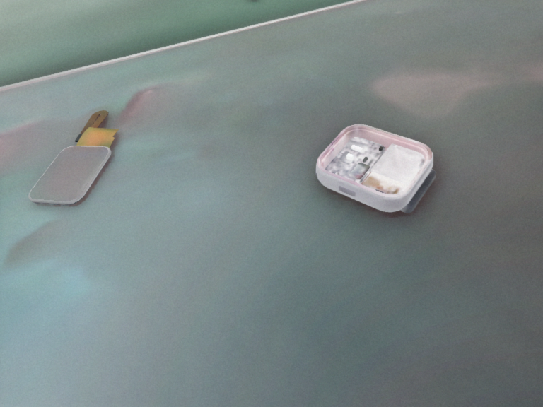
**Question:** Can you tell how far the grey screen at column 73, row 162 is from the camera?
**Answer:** Approx. 23.8 cm

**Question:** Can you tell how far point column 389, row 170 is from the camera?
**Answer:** Approx. 18.2 cm

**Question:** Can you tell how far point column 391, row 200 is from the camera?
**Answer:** Approx. 16.8 cm

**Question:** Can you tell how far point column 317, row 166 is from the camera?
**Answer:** Approx. 18.7 cm

